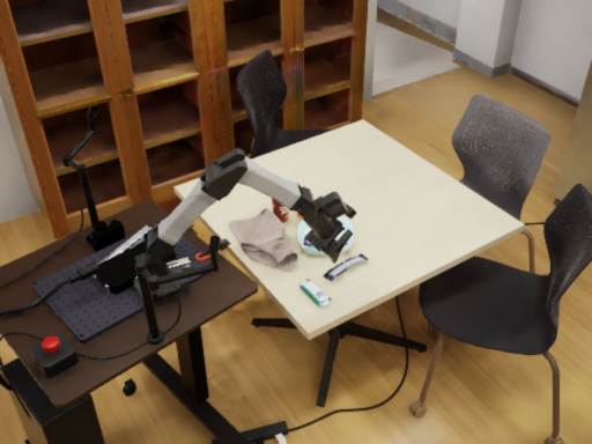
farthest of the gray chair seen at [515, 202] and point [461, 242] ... the gray chair seen at [515, 202]
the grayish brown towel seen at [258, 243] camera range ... 2.20 m
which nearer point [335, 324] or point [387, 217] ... point [335, 324]
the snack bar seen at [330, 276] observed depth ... 2.12 m
